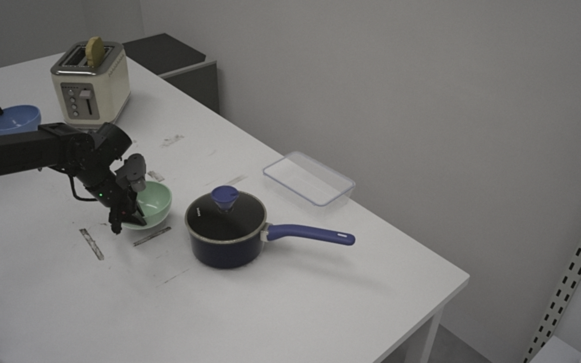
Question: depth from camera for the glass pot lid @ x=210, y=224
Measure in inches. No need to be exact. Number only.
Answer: 40

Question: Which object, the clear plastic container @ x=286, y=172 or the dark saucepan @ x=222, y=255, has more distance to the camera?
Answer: clear plastic container

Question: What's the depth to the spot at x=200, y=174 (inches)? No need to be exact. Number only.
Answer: 52

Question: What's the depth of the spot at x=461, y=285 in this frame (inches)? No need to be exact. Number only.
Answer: 41

